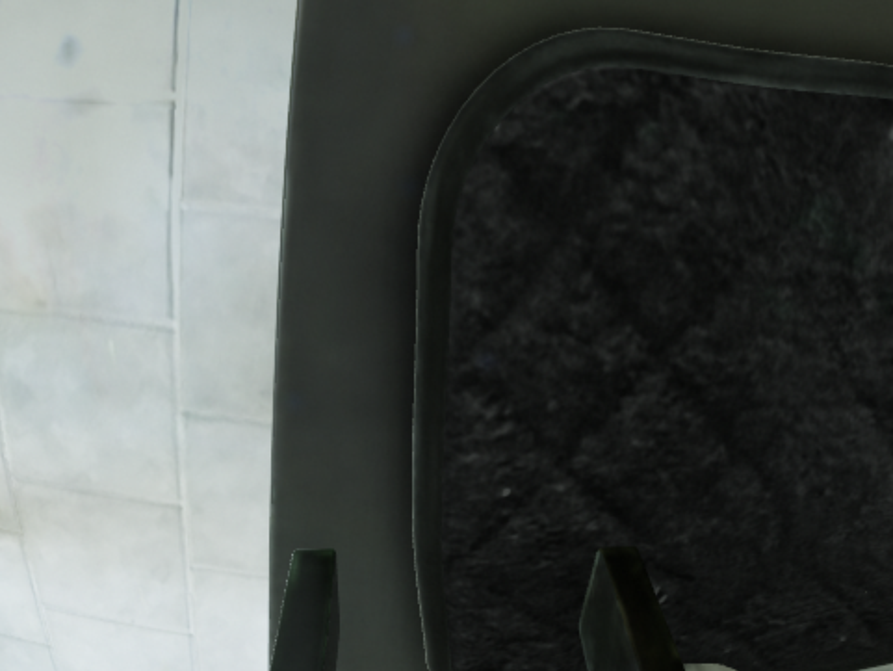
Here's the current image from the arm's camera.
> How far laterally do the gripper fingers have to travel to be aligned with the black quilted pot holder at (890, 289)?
right by 0.092 m
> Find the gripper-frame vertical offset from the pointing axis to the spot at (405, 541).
down by 0.021 m
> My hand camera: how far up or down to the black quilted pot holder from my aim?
up by 0.048 m
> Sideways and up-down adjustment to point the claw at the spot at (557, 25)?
right by 0.018 m, then up by 0.091 m
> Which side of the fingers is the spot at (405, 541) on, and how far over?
left by 0.007 m
